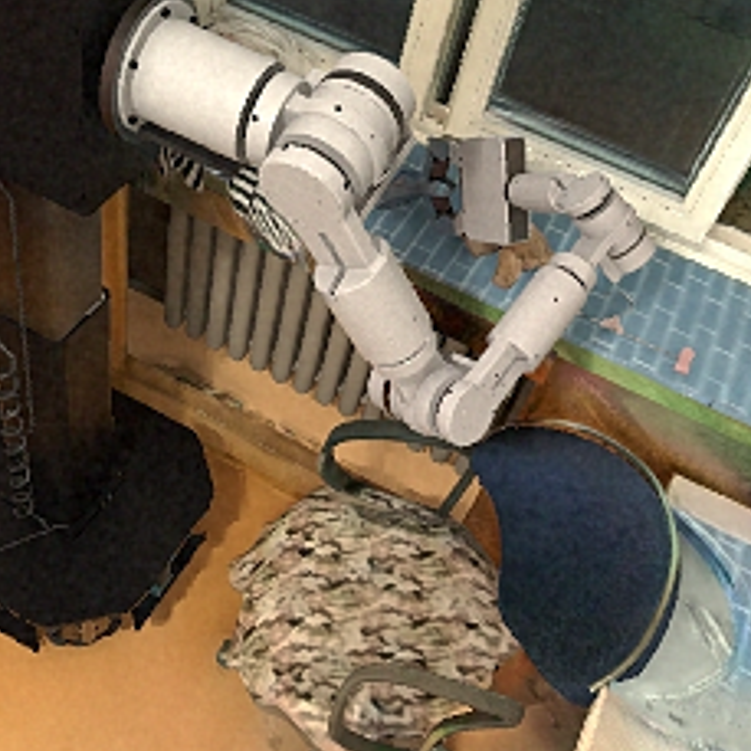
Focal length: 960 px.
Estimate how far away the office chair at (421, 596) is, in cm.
159.1
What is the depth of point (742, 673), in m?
1.423
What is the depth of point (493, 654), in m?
1.687
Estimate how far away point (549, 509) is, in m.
1.569
